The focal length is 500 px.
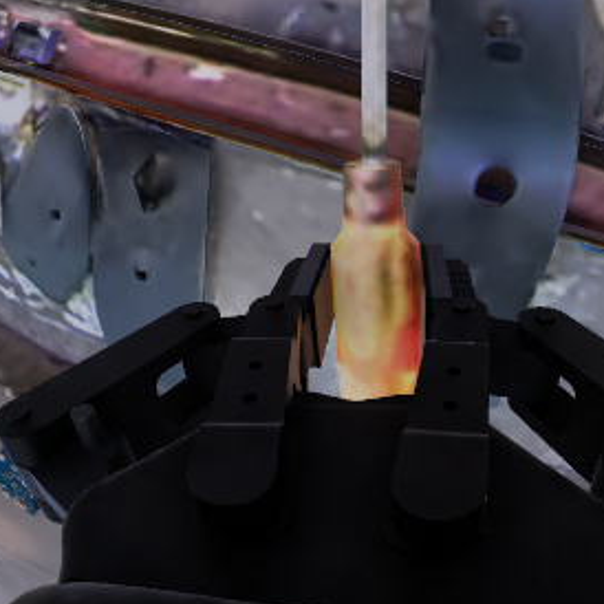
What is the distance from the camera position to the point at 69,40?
0.25 metres

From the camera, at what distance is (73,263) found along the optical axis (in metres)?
0.32

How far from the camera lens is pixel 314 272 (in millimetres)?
134

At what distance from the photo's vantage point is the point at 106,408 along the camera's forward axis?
93mm

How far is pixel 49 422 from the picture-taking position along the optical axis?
0.272 ft

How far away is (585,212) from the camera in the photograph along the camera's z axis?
244mm

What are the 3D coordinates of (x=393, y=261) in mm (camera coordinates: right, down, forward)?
(25, -11, 132)

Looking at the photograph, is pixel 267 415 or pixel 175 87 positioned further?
pixel 175 87

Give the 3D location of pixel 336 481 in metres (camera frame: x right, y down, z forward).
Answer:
(0.004, 0.027, 0.072)

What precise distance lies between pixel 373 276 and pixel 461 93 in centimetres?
12.2

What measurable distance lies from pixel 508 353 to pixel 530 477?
1.60 inches

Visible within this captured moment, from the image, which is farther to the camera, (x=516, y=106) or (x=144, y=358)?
(x=516, y=106)

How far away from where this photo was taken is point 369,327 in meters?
0.14

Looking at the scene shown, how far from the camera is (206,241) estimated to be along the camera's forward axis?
0.29 m

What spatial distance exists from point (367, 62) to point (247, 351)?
81mm

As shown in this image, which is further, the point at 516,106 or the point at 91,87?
the point at 91,87
